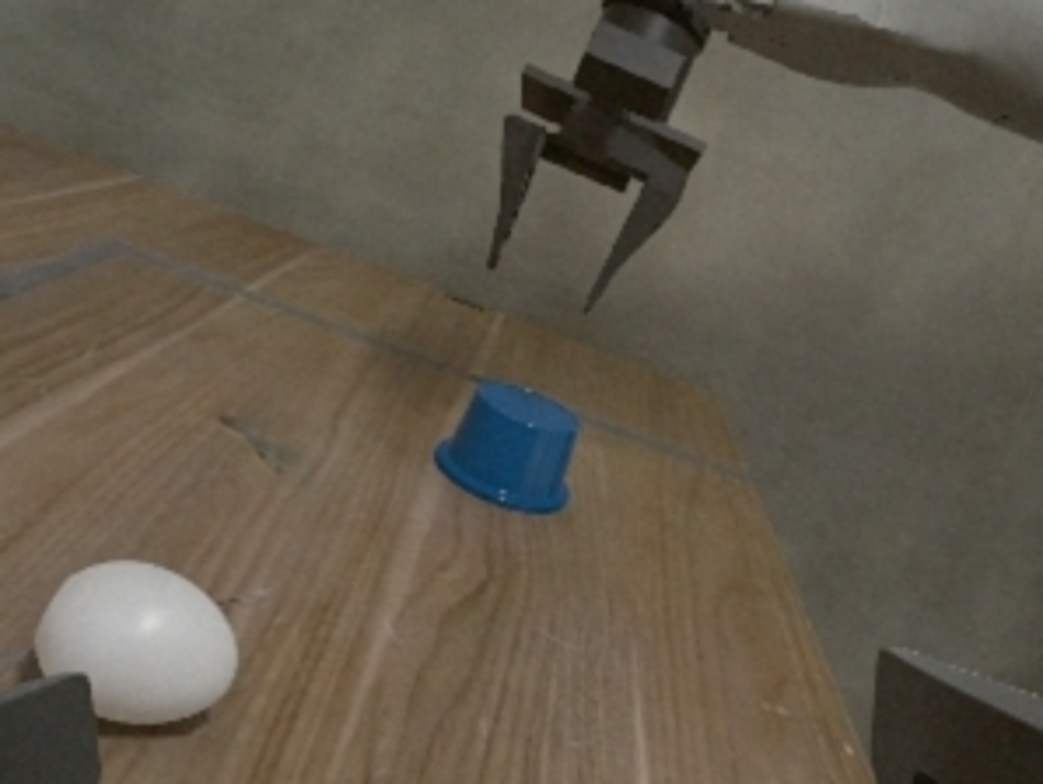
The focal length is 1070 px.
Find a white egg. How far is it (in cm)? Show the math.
Position in the image: (103, 617)
Edge pixels: (63, 583), (212, 703)
Size in pixels = sqrt((212 - 63)^2 + (703 - 583)^2) = 191 px
Physical size ≈ 5.6 cm
Distance from the camera = focal length * physical size / size in pixels = 1070 * 5.6 / 191 = 31.4 cm
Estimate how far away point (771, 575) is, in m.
0.627
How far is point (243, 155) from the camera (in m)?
0.955
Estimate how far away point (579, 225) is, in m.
0.970
